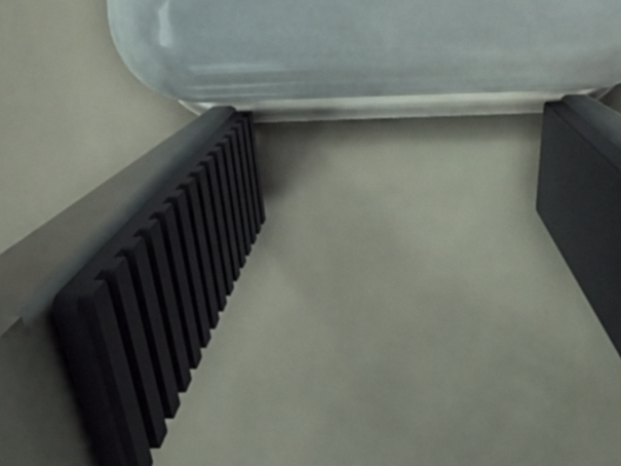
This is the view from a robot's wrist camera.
Query: Depth ordering question: the spot at (164, 1) in front of the spot at (456, 325) relative to the camera?
Result: Yep
Query: The spot at (556, 222): less than 0.2 metres from camera?
Result: Yep
Query: please estimate depth for the spot at (9, 35)
Give it in m. Digits only.
Result: 0.125
Query: What is the distance between the spot at (370, 0) and the spot at (9, 35), measured point to point in m? Digits only.
Result: 0.077
Query: Nearer to camera: the spot at (208, 36), or the spot at (500, 334)?
Result: spot at (208, 36)
